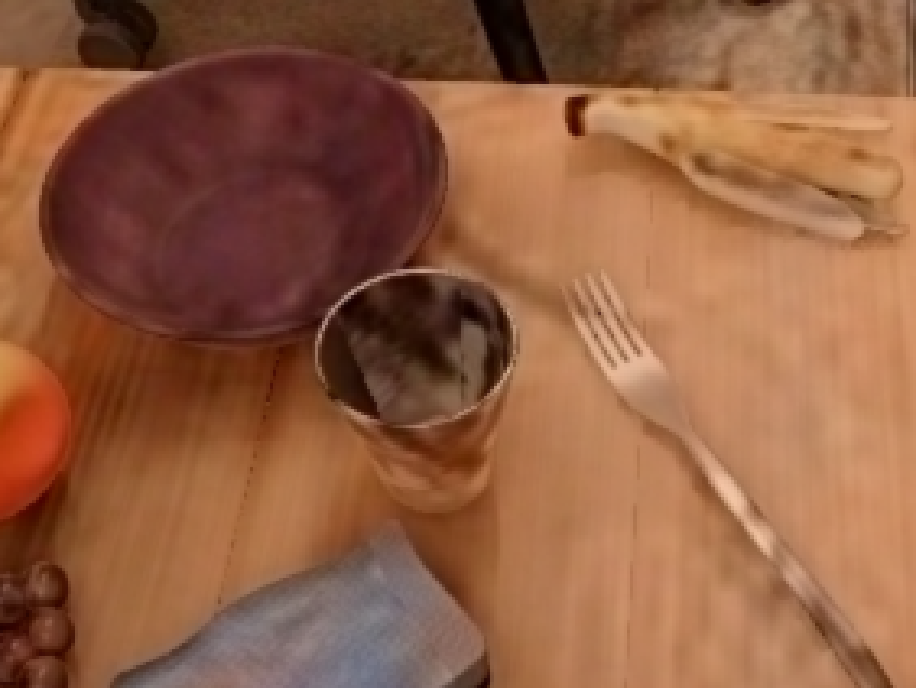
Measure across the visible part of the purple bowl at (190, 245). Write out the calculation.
Real size ≈ 16.5 cm
Edges: (38, 197), (445, 197)
Size in pixels = 445 - 38 = 407 px
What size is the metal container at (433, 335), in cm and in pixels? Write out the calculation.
Real size ≈ 8.4 cm
Edges: (372, 279), (493, 470)
Size in pixels = sqrt((493 - 372)^2 + (470 - 279)^2) = 226 px
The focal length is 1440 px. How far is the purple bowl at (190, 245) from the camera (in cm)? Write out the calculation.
Depth = focal length * real size / size in pixels = 1440 * 16.5 / 407 = 58.4 cm
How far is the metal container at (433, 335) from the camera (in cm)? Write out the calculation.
Depth = focal length * real size / size in pixels = 1440 * 8.4 / 226 = 53.5 cm
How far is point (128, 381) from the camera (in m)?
0.586
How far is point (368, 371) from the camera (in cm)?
53.4
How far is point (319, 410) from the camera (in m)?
0.577
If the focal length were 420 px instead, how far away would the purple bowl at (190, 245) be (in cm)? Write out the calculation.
Depth = focal length * real size / size in pixels = 420 * 16.5 / 407 = 17.0 cm
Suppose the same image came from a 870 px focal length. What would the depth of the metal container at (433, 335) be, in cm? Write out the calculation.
Depth = focal length * real size / size in pixels = 870 * 8.4 / 226 = 32.3 cm
